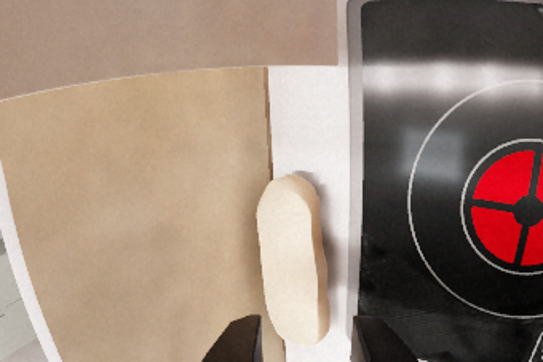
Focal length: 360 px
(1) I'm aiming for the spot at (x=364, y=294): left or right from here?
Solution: right
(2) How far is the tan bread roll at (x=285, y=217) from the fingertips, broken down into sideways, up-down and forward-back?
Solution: 0.010m to the left / 0.039m up / 0.041m forward
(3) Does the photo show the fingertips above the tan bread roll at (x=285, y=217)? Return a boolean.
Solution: false
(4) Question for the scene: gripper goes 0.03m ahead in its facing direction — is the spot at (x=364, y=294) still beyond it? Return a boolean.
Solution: true
